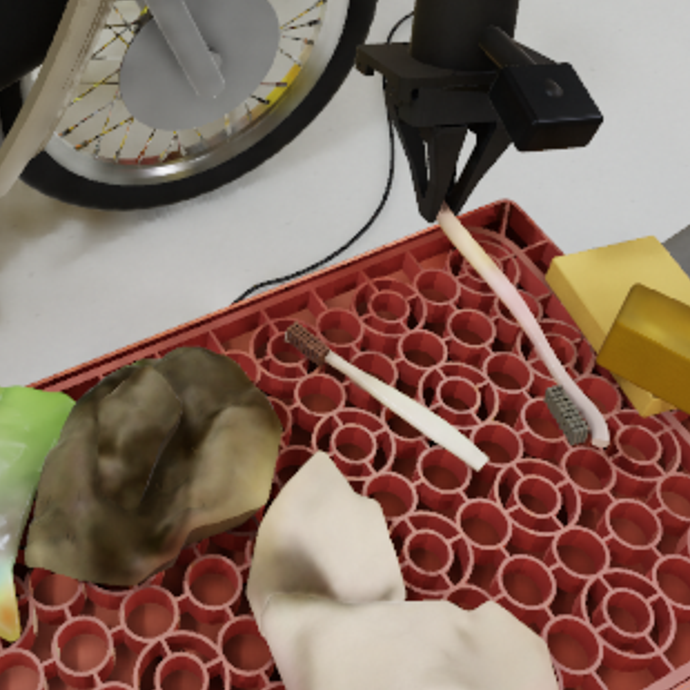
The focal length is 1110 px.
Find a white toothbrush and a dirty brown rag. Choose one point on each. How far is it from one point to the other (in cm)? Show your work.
White toothbrush: at (301, 339), depth ≈ 64.5 cm
Dirty brown rag: at (148, 424), depth ≈ 55.4 cm
Gap in the image plane ≈ 9.0 cm
Depth gap = 64.5 − 55.4 = 9.1 cm
Total distance = √(gap in the image plane² + depth gap²) = √(9.0² + 9.1²) = 12.8 cm
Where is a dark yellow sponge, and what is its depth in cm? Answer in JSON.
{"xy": [684, 357], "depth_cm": 58.8}
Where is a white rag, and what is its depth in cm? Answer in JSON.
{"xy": [361, 655], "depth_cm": 51.5}
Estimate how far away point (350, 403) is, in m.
0.656
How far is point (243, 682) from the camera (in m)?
0.538
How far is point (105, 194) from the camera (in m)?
1.483
